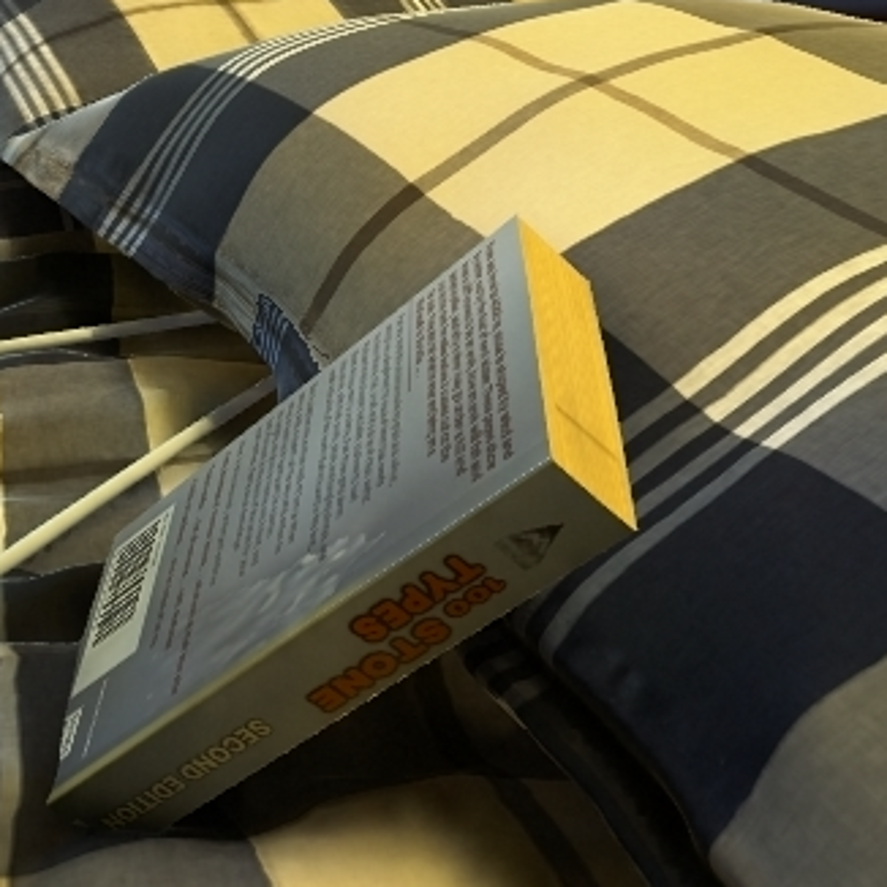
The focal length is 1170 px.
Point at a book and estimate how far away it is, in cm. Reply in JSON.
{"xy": [482, 455], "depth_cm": 24.0}
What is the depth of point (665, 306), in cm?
30.9
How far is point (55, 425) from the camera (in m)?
0.485
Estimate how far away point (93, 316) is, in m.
0.598
